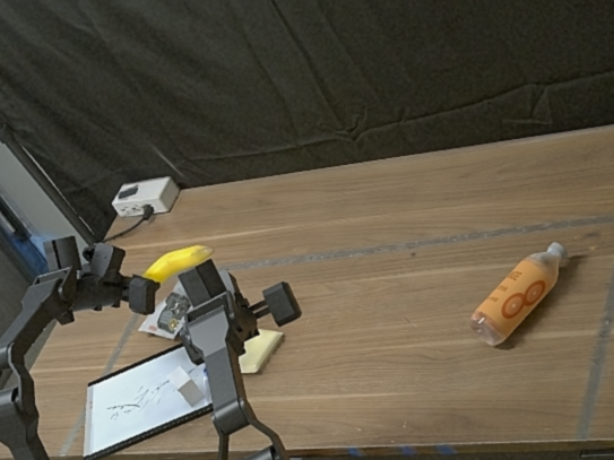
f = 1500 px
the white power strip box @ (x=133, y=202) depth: 10.8 feet
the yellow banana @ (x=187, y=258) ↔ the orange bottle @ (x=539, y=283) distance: 2.1 feet
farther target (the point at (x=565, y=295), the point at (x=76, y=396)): The point at (x=76, y=396)
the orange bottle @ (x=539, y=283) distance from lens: 8.2 feet
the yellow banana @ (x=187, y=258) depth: 8.9 feet
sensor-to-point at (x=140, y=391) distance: 9.3 feet
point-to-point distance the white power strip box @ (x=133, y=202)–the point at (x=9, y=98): 1.1 feet
